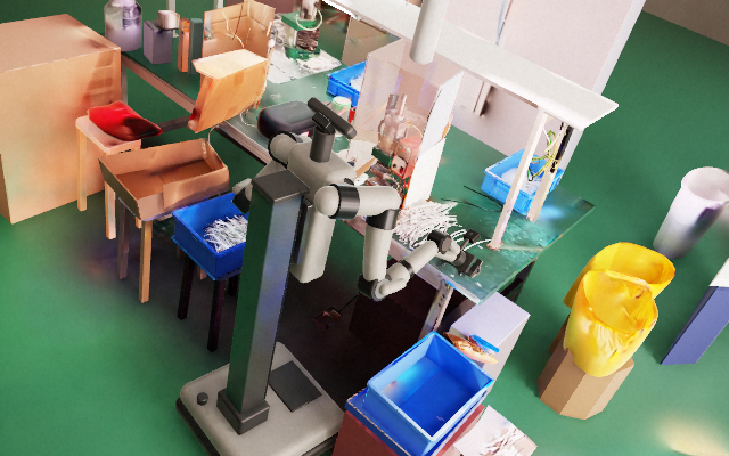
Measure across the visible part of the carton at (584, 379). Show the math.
Physical span ≈ 32.2 cm
Edges: (549, 359), (612, 396)
Apparent span = √((612 - 549)² + (396 - 359)²) = 73 px
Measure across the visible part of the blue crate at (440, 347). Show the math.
Physical span ≈ 30.6 cm
Edges: (394, 360), (457, 421)
Apparent span = √((457 - 394)² + (421 - 360)²) = 88 px
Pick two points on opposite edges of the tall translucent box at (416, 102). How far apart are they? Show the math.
Physical span ≈ 37.5 cm
Edges: (361, 87), (452, 112)
Apparent span = √((452 - 361)² + (112 - 87)²) = 94 px
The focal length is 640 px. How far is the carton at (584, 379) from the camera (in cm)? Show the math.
Depth = focal length · physical span / apparent span = 640 · 32.2 / 73 = 282.3 cm
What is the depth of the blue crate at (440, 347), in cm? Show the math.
Depth = focal length · physical span / apparent span = 640 · 30.6 / 88 = 222.5 cm
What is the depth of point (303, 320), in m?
3.050
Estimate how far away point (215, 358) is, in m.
2.766
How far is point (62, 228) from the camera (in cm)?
319.5
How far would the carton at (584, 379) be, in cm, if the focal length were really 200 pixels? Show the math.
Depth = focal length · physical span / apparent span = 200 · 32.2 / 73 = 88.2 cm
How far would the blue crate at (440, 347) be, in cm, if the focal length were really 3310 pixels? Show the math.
Depth = focal length · physical span / apparent span = 3310 · 30.6 / 88 = 1151.0 cm
